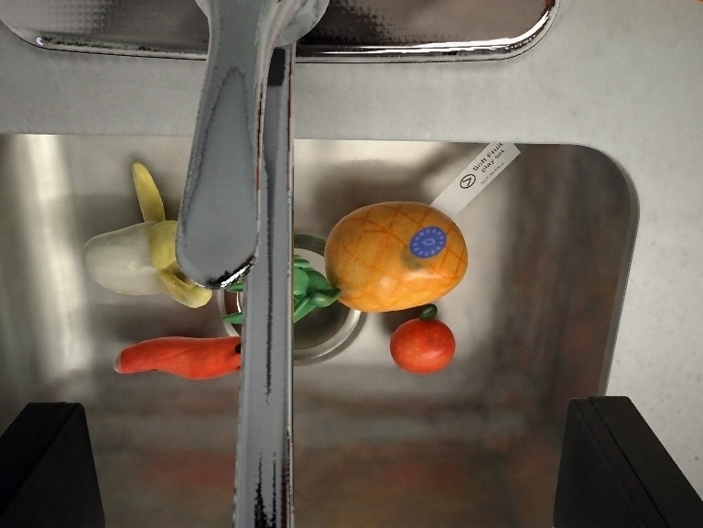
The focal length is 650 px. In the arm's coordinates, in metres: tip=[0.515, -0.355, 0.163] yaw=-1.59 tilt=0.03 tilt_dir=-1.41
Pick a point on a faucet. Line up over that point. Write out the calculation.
Faucet: pixel (239, 47)
Spot straight below the gripper: (329, 135)
Gap right in the image ≈ -0.020 m
Gap up in the image ≈ 0.050 m
Image right, in the arm's axes = (cos(yaw), sin(yaw)) = (cos(-1.59), sin(-1.59)) = (-0.019, -1.000)
Image up, in the arm's axes = (-sin(yaw), cos(yaw)) = (1.000, -0.019)
Move = gap right · image right + gap up · image up = -0.020 · (-0.019, -1.000) + 0.050 · (1.000, -0.019) = (0.050, 0.019) m
Target = tip + move = (0.515, -0.355) + (0.050, 0.019) = (0.565, -0.336) m
Length of the move = √(0.050² + 0.019²) = 0.053 m
Lined up before the move (within 0.02 m)? 0.053 ≥ 0.02, so no
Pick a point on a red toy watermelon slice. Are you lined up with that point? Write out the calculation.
Red toy watermelon slice: pixel (182, 354)
Spot straight below the gripper: (329, 135)
Gap right in the image ≈ -0.112 m
Gap up in the image ≈ -0.179 m
Image right, in the arm's axes = (cos(yaw), sin(yaw)) = (cos(-1.59), sin(-1.59)) = (-0.019, -1.000)
Image up, in the arm's axes = (-sin(yaw), cos(yaw)) = (1.000, -0.019)
Move = gap right · image right + gap up · image up = -0.112 · (-0.019, -1.000) + (-0.179) · (1.000, -0.019) = (-0.177, 0.115) m
Target = tip + move = (0.515, -0.355) + (-0.177, 0.115) = (0.338, -0.240) m
Length of the move = √((-0.177)² + 0.115²) = 0.211 m
Lined up (within 0.02 m)? 0.211 ≥ 0.02, so no
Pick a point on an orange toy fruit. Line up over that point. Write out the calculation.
Orange toy fruit: pixel (372, 275)
Spot straight below the gripper: (329, 135)
Gap right in the image ≈ 0.027 m
Gap up in the image ≈ -0.105 m
Image right, in the arm's axes = (cos(yaw), sin(yaw)) = (cos(-1.59), sin(-1.59)) = (-0.019, -1.000)
Image up, in the arm's axes = (-sin(yaw), cos(yaw)) = (1.000, -0.019)
Move = gap right · image right + gap up · image up = 0.027 · (-0.019, -1.000) + (-0.105) · (1.000, -0.019) = (-0.106, -0.025) m
Target = tip + move = (0.515, -0.355) + (-0.106, -0.025) = (0.409, -0.380) m
Length of the move = √((-0.106)² + (-0.025)²) = 0.109 m
Lined up before the move (within 0.02 m)? 0.109 ≥ 0.02, so no
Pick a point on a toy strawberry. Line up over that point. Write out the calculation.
Toy strawberry: pixel (409, 347)
Spot straight below the gripper: (329, 135)
Gap right in the image ≈ 0.057 m
Gap up in the image ≈ -0.179 m
Image right, in the arm's axes = (cos(yaw), sin(yaw)) = (cos(-1.59), sin(-1.59)) = (-0.019, -1.000)
Image up, in the arm's axes = (-sin(yaw), cos(yaw)) = (1.000, -0.019)
Move = gap right · image right + gap up · image up = 0.057 · (-0.019, -1.000) + (-0.179) · (1.000, -0.019) = (-0.180, -0.054) m
Target = tip + move = (0.515, -0.355) + (-0.180, -0.054) = (0.335, -0.409) m
Length of the move = √((-0.180)² + (-0.054)²) = 0.188 m
Lined up before the move (within 0.02 m)? 0.188 ≥ 0.02, so no
